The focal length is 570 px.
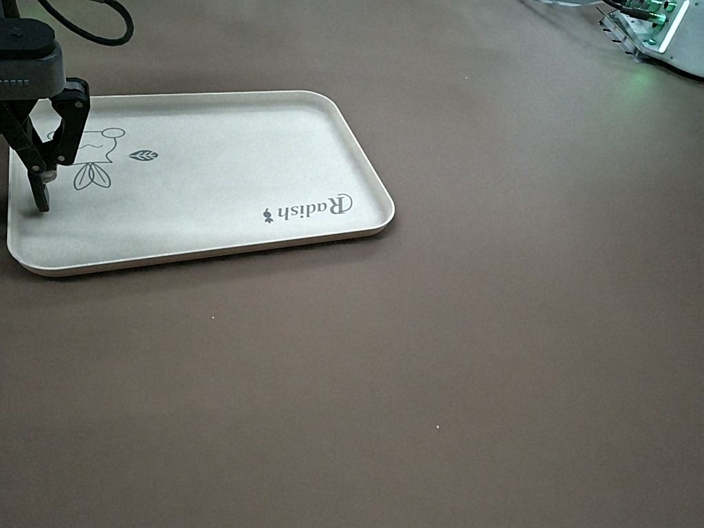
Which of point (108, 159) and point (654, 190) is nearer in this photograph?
point (108, 159)

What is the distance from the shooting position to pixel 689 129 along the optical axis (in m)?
0.76

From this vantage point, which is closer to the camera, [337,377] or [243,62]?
[337,377]

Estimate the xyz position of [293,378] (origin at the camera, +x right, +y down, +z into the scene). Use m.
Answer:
(-0.040, 0.079, 0.389)

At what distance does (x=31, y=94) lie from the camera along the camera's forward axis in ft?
0.96

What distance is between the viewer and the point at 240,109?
59.4 centimetres

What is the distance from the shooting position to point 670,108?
2.594ft

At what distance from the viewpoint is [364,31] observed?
0.78 metres

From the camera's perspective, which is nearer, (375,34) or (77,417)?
(77,417)

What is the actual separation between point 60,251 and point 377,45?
1.670ft

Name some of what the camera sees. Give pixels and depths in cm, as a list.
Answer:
- white tray [299,153]: 56.0 cm

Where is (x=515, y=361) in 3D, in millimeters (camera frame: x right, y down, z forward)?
(125, 75, 434)

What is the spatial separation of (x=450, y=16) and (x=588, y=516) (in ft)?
2.45

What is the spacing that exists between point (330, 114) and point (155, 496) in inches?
16.63

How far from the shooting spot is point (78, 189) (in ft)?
1.55

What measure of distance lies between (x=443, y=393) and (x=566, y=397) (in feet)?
0.32

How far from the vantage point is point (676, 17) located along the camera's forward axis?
845 mm

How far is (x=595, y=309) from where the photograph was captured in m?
0.49
